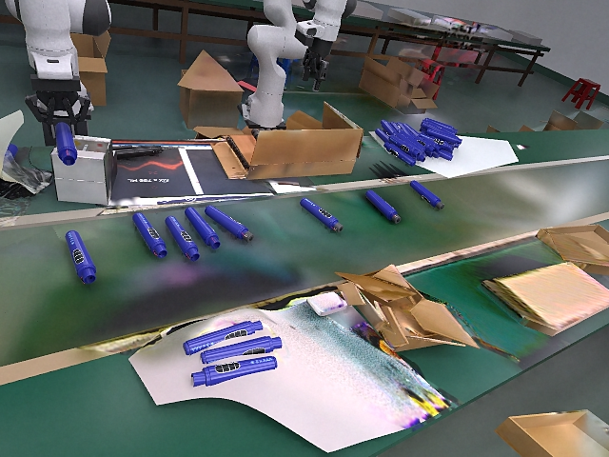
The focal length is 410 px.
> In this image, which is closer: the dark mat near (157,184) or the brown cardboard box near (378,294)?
The brown cardboard box
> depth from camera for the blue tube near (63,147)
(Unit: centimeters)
Approx. 94cm
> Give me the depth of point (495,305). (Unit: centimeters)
Approx. 123cm
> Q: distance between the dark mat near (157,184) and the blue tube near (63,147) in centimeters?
Approx. 37cm
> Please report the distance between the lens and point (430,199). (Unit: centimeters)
Approx. 162cm
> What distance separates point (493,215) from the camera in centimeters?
Approx. 170cm
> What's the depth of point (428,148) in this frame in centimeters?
Approx. 191cm
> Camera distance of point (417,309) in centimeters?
Approx. 106cm
